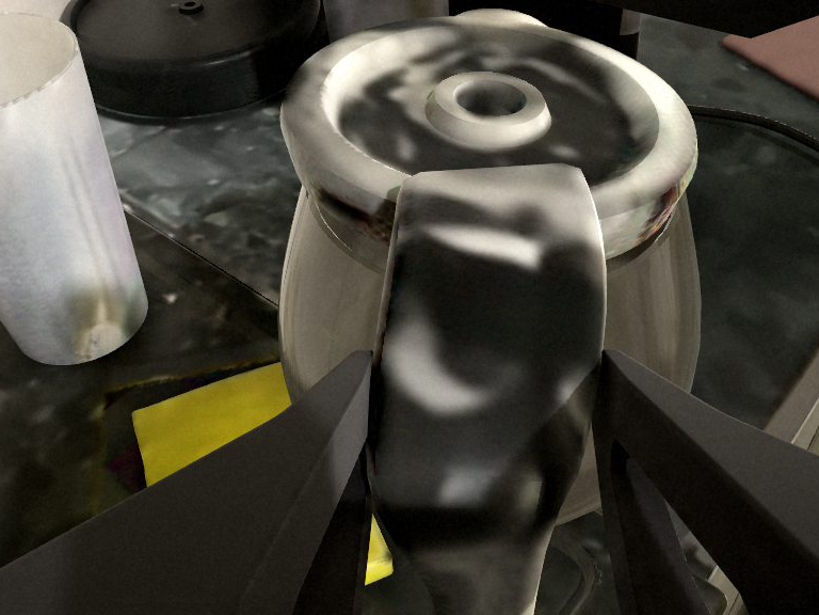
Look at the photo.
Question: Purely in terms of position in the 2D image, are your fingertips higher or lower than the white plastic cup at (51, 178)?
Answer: lower

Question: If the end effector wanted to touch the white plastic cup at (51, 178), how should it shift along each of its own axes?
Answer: left 16.7 cm, then down 5.7 cm, then forward 21.7 cm

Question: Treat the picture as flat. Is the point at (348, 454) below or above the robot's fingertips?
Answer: below

